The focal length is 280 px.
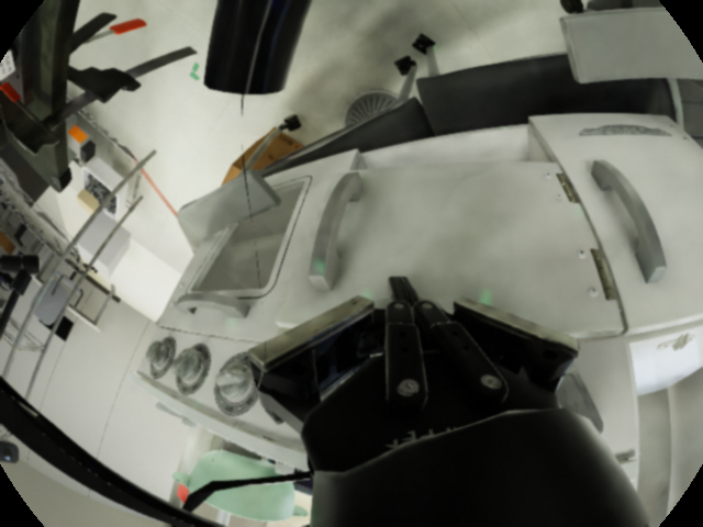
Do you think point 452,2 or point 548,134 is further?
point 452,2

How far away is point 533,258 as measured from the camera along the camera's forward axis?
164 millimetres

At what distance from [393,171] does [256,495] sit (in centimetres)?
34.2

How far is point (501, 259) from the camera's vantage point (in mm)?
172

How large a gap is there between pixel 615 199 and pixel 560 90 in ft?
0.716

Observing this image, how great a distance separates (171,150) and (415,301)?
4.505 ft

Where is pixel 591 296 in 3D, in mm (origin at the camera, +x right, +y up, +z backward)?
(154, -22, -132)

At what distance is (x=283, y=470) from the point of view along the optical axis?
0.206 m

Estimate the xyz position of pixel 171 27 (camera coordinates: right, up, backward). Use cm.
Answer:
(-62.7, 82.2, -57.7)

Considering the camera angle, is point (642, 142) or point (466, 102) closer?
point (642, 142)

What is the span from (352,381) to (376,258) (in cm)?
13.0

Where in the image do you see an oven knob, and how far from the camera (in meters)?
(157, 350), 0.266 meters

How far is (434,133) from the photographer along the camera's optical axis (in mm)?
423

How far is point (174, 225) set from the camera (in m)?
1.524

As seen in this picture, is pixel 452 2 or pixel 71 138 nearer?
pixel 452 2

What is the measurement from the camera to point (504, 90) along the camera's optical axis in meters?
0.292

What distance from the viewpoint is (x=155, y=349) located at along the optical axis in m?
0.264

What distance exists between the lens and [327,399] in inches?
2.96
